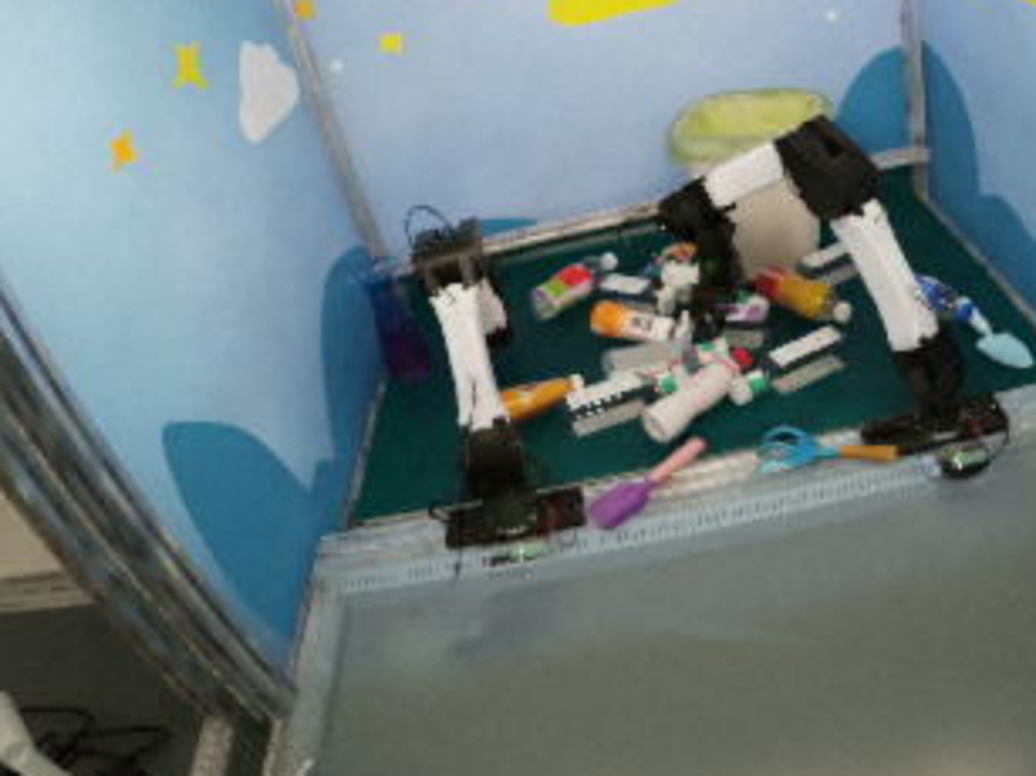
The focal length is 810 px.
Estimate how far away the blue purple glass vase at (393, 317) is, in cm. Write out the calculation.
Actual span ≈ 23.4 cm
Edge pixels: (367, 259), (421, 377)
Apparent span = sqrt((421 - 367)^2 + (377 - 259)^2) = 130 px
Depth = focal length * actual span / apparent span = 810 * 23.4 / 130 = 145.8 cm
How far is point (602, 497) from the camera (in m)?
1.113
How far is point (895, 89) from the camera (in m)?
1.579
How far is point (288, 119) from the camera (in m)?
1.386
